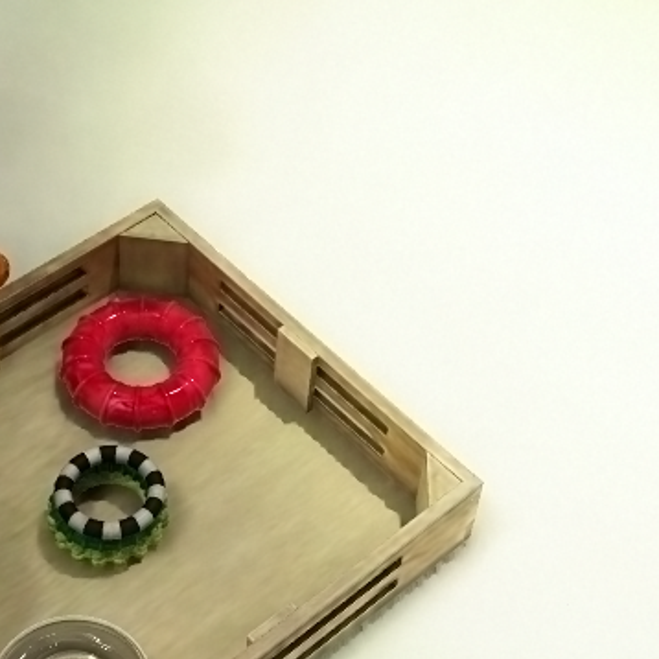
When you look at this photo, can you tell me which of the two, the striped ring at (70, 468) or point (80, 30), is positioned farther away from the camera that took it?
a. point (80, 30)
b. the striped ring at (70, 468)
a
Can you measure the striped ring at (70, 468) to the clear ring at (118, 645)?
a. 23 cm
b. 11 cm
b
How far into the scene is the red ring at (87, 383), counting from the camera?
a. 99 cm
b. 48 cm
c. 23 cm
a
